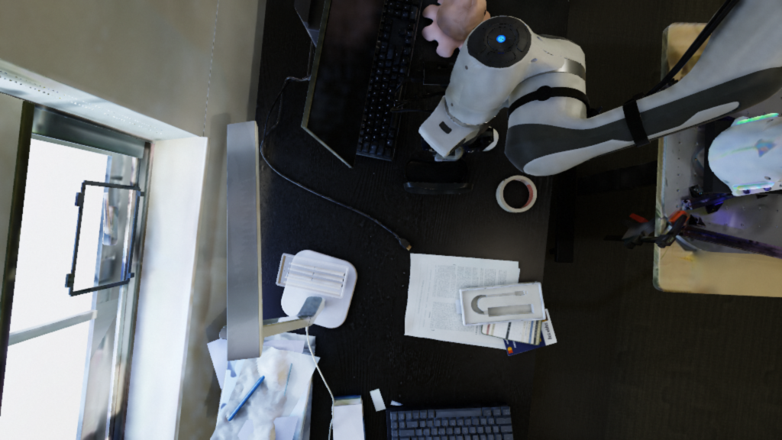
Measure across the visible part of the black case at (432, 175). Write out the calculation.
Physical span ≈ 16.2 cm
Endpoints: (404, 175), (467, 175)
Apparent span = 467 - 404 = 63 px
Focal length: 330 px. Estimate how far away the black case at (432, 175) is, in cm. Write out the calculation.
Depth = focal length · physical span / apparent span = 330 · 16.2 / 63 = 84.9 cm
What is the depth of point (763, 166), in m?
0.692
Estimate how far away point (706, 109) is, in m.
0.326
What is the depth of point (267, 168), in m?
0.883
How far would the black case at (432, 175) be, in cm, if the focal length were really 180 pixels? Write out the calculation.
Depth = focal length · physical span / apparent span = 180 · 16.2 / 63 = 46.3 cm
